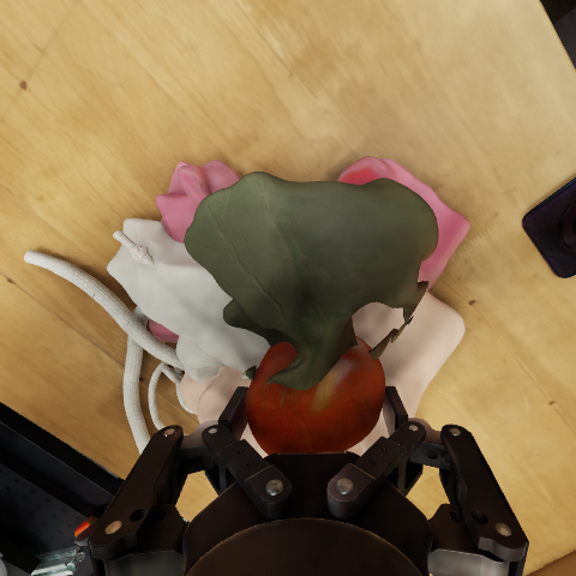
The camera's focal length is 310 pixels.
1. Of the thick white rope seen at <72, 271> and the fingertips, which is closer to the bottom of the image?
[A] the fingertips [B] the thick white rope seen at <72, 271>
[A]
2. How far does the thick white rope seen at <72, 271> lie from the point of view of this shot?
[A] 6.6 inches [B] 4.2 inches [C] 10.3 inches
[C]
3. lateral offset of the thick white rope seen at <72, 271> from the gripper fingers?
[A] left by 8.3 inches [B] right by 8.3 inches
[A]
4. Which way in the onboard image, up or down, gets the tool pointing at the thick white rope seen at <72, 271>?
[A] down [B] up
[B]
